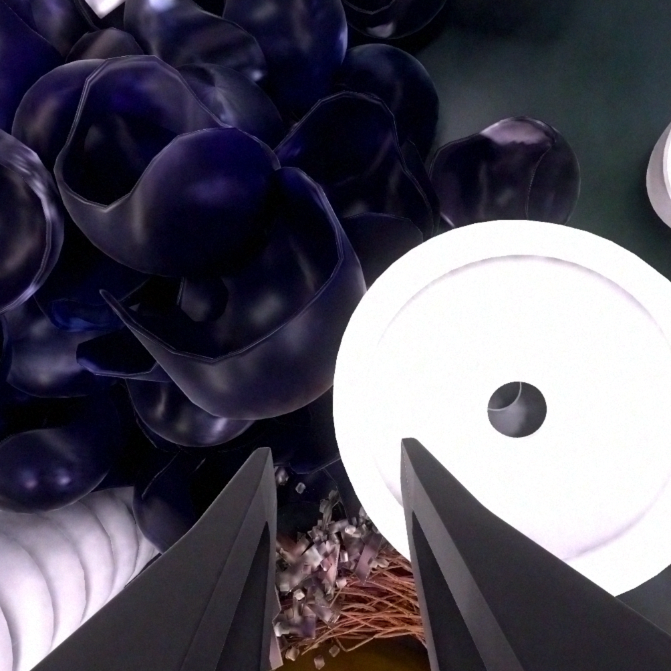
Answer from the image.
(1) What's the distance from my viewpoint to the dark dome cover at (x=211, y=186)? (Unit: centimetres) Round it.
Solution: 22
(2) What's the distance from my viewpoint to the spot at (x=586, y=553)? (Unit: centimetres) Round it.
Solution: 15
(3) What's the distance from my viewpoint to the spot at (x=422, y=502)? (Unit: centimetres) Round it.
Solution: 9
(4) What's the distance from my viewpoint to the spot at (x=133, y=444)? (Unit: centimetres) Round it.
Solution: 47
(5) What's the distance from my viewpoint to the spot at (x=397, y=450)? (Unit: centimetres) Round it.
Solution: 15
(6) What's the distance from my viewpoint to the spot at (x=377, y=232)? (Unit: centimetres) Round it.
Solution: 25
